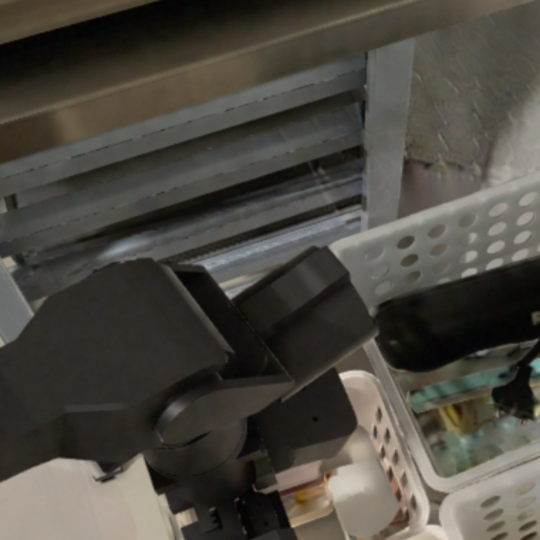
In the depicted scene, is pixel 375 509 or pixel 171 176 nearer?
pixel 375 509

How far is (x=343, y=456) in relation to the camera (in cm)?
77.4

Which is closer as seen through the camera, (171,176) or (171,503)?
(171,503)

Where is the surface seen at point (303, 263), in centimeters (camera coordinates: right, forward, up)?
(1.6, 51.0, 0.3)

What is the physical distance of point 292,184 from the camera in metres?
1.157

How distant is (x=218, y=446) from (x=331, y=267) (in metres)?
0.104

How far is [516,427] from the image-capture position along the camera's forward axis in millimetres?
750

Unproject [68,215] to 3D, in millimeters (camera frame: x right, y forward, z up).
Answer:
(-190, 1043, 51)

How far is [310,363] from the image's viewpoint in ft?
1.691

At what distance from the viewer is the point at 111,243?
44.67 inches

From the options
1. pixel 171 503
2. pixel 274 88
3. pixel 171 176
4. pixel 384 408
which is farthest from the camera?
pixel 171 176

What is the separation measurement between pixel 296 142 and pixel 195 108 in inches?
5.18

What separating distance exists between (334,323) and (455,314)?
267 millimetres

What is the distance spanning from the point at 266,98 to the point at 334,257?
496mm

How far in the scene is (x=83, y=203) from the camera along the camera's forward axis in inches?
41.26

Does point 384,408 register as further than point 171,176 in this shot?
No

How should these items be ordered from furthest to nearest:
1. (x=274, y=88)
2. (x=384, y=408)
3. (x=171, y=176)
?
(x=171, y=176) → (x=274, y=88) → (x=384, y=408)

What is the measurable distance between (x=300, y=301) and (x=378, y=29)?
0.342 m

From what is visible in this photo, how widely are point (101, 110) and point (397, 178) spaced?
454 millimetres

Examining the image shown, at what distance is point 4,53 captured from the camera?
0.760 meters

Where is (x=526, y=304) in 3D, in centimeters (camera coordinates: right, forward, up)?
(18.5, 75.6, -2.5)

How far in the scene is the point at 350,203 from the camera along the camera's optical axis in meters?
1.251

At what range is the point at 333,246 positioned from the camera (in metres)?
0.722
